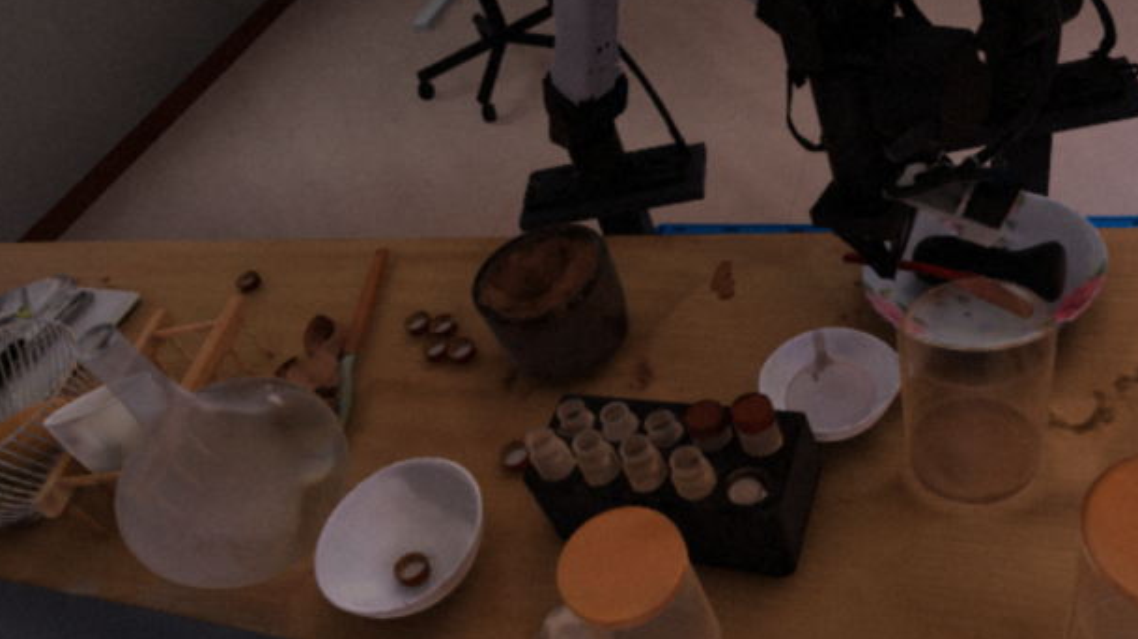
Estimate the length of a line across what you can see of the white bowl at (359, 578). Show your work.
Physical span ≈ 15.0 cm
Edges: (336, 605), (468, 472)
Span in pixels = √((468 − 336)² + (605 − 472)²) = 187 px
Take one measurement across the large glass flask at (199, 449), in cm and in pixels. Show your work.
Physical span ≈ 17.3 cm
Edges: (160, 575), (221, 381)
Span in pixels = √((221 − 160)² + (575 − 381)²) = 203 px
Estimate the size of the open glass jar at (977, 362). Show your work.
Physical span ≈ 16.8 cm
Edges: (977, 278), (977, 507)
Span in pixels = 507 − 278 = 229 px
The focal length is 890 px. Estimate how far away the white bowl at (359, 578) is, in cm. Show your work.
Depth = focal length × physical span / span in pixels = 890 × 15.0 / 187 = 71.4 cm
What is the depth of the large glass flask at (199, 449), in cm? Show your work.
Depth = focal length × physical span / span in pixels = 890 × 17.3 / 203 = 75.8 cm
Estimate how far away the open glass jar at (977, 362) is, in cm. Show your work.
Depth = focal length × physical span / span in pixels = 890 × 16.8 / 229 = 65.3 cm
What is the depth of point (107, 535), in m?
0.918
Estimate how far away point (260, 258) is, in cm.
119.0
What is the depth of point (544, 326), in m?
0.811
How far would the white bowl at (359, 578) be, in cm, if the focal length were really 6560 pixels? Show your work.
Depth = focal length × physical span / span in pixels = 6560 × 15.0 / 187 = 526.2 cm
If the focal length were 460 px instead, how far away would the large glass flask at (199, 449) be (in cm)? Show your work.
Depth = focal length × physical span / span in pixels = 460 × 17.3 / 203 = 39.2 cm
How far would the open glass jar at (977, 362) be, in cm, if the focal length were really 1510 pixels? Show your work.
Depth = focal length × physical span / span in pixels = 1510 × 16.8 / 229 = 110.8 cm
